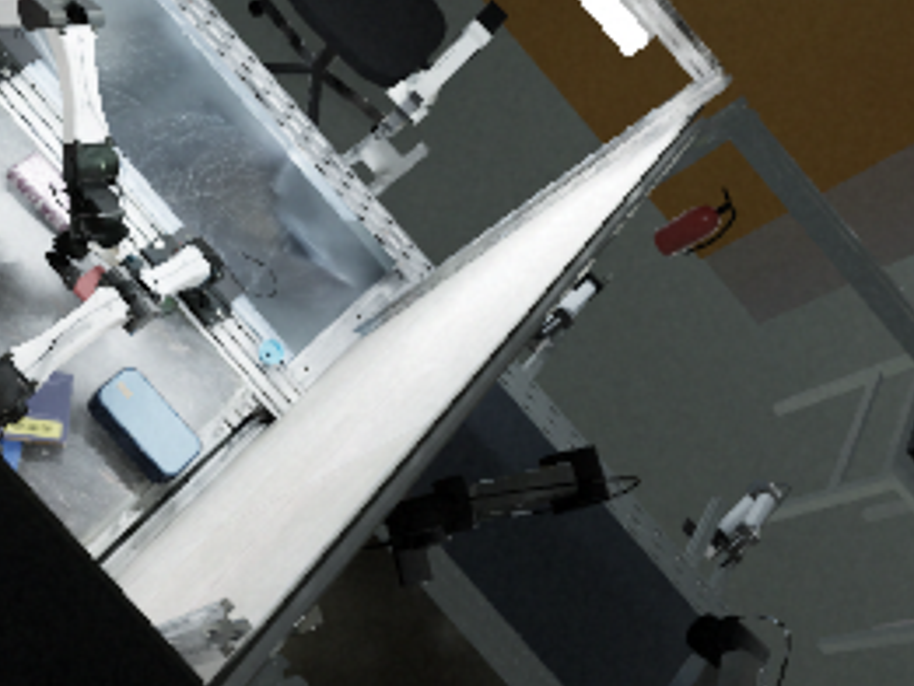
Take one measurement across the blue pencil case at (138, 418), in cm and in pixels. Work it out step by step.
True size ≈ 19.9 cm
Opposite edges: (105, 381), (182, 468)
Size in the image = √((182 − 105)² + (468 − 381)²) = 116 px
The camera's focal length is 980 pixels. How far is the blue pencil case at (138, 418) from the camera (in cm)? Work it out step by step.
Distance from the camera = focal length × true size ÷ size in the image = 980 × 19.9 ÷ 116 = 168.1 cm
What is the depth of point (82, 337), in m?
1.43
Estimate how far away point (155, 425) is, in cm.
169.5
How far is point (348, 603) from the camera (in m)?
1.81
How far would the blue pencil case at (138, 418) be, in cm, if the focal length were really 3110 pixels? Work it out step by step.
Distance from the camera = focal length × true size ÷ size in the image = 3110 × 19.9 ÷ 116 = 533.5 cm
